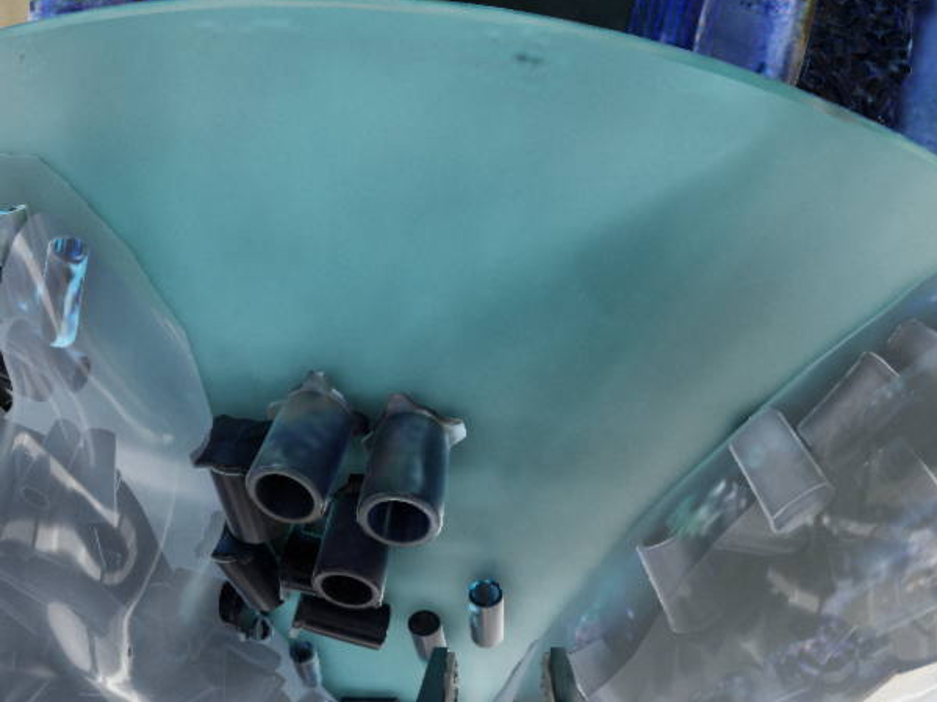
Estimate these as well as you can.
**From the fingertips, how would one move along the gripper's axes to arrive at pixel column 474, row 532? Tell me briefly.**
That's 0.008 meters left, 0.034 meters up and 0.029 meters forward.

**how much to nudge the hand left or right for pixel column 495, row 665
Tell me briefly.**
Approximately 0.002 meters left.

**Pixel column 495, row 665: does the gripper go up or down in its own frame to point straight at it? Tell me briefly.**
Move down.

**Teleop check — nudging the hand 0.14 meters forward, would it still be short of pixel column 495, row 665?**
no

